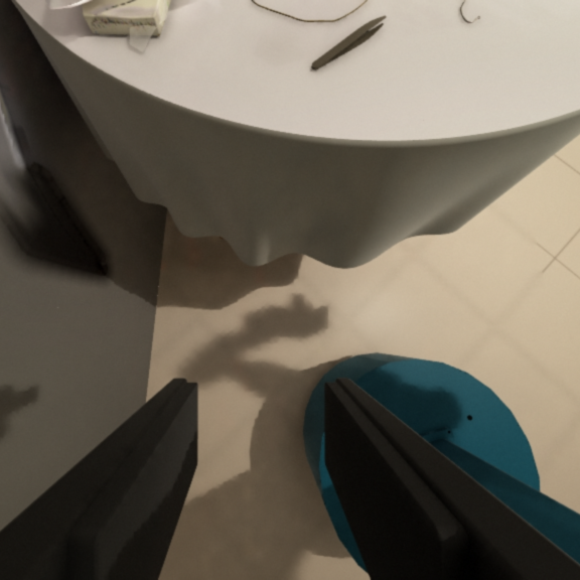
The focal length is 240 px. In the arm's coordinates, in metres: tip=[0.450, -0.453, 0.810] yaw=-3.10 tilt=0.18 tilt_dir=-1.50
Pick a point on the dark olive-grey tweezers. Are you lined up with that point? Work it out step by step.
Dark olive-grey tweezers: at (328, 57)
Where the gripper would land: (258, 340)
Offset right in the picture ≈ 0.068 m
Offset up in the picture ≈ 0.284 m
Picture right, in the arm's axes = (cos(yaw), sin(yaw)) = (cos(-3.10), sin(-3.10)) = (-0.999, -0.042)
Picture up, in the arm's axes = (-sin(yaw), cos(yaw)) = (0.042, -0.999)
Move = offset right * picture right + offset up * picture up = 0.068 * (-0.999, -0.042) + 0.284 * (0.042, -0.999) = (-0.056, -0.287) m
New position = tip + move = (0.450, -0.453) + (-0.056, -0.287) = (0.394, -0.740) m
Distance to move = sqrt((-0.056)^2 + (-0.287)^2) = 0.292 m
Lined up (within 0.02 m)? 0.292 >= 0.02, so no
